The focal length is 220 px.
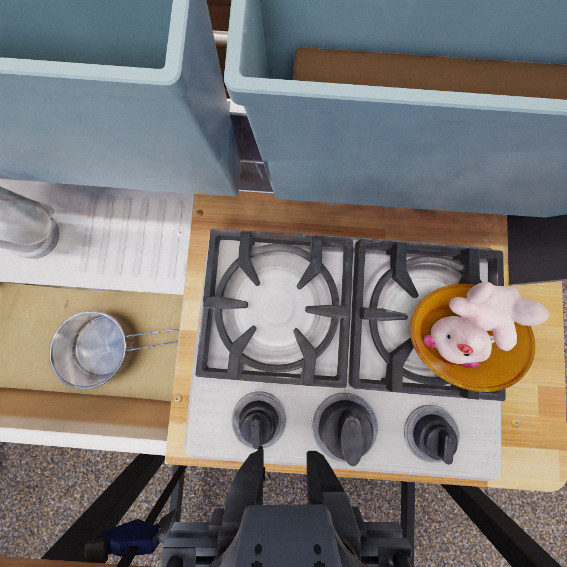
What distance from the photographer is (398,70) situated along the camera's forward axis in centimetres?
9.2

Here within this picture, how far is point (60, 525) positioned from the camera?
0.688 meters

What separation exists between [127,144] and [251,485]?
17.3cm

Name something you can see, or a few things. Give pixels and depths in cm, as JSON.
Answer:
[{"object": "silver metal pan", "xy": [109, 340], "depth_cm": 30.7}, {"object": "pink stuffed pig", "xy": [480, 308], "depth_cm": 15.4}, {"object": "stove knob", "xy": [257, 431], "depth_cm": 17.9}]

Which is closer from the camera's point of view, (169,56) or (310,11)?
(169,56)

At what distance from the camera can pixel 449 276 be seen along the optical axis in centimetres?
21.2

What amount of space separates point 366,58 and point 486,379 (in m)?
0.216

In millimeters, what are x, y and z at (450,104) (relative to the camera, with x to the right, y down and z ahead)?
(48, -51, 62)

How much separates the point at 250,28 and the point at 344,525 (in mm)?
181

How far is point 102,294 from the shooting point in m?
0.318

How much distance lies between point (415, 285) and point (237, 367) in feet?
0.585

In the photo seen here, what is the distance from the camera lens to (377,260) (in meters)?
0.213

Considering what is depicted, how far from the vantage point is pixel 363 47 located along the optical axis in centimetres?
9.3

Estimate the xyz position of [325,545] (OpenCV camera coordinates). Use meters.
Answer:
(0.012, 0.072, 0.060)

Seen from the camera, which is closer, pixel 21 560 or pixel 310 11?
pixel 310 11

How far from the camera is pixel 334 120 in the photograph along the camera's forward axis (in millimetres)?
77

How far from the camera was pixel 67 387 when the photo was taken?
301mm

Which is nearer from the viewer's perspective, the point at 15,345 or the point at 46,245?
the point at 46,245
